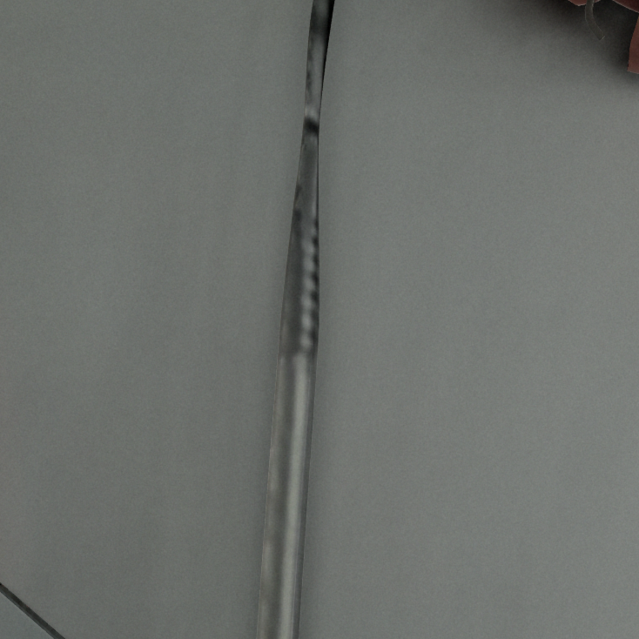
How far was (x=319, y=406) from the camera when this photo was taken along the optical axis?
0.156 metres

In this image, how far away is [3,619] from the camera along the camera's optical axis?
5.69 inches

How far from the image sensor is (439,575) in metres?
0.148

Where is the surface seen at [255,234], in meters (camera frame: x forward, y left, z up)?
(0.164, 0.008, 0.011)

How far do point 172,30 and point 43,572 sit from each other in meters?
0.077

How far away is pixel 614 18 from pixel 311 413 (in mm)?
87

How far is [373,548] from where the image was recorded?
0.149 m

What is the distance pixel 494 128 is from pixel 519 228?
0.59 inches

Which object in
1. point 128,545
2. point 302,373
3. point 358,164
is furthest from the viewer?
point 358,164

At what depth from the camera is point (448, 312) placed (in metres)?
0.161

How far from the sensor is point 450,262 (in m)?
0.164

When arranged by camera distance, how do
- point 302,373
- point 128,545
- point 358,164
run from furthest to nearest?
point 358,164 → point 128,545 → point 302,373

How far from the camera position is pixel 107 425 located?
0.154 meters

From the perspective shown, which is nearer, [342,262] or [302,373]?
[302,373]

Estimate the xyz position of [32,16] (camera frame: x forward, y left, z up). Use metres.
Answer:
(0.175, 0.040, 0.042)

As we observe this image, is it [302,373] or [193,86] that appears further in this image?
[193,86]

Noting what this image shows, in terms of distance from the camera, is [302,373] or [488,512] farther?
[488,512]

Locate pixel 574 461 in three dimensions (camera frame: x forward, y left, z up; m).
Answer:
(0.154, -0.032, -0.018)

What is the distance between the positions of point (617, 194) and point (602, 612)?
0.183 feet

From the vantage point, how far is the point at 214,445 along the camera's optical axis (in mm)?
153

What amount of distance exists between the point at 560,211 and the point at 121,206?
0.191ft

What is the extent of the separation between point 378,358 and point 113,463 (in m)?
0.036

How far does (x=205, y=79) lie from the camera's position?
17.3 cm
